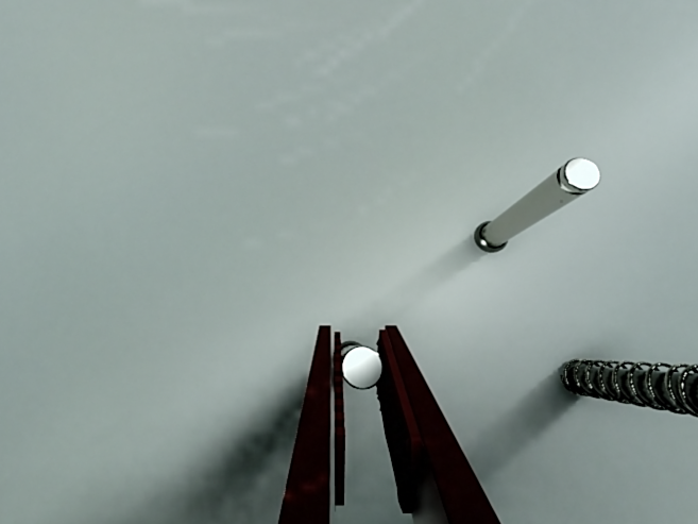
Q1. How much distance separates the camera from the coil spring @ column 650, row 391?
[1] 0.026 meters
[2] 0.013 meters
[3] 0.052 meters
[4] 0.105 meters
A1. [4] 0.105 meters

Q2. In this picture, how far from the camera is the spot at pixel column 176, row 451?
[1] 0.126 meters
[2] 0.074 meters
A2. [1] 0.126 meters

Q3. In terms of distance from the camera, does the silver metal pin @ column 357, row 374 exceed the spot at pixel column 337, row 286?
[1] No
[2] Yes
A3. [1] No

